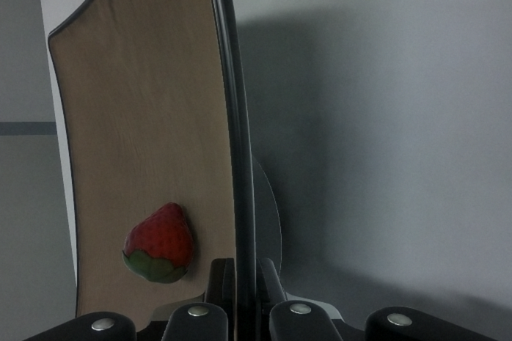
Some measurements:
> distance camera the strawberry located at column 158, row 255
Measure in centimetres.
Approximately 18.7 cm.
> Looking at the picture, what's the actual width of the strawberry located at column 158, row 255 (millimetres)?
Approximately 32 mm.
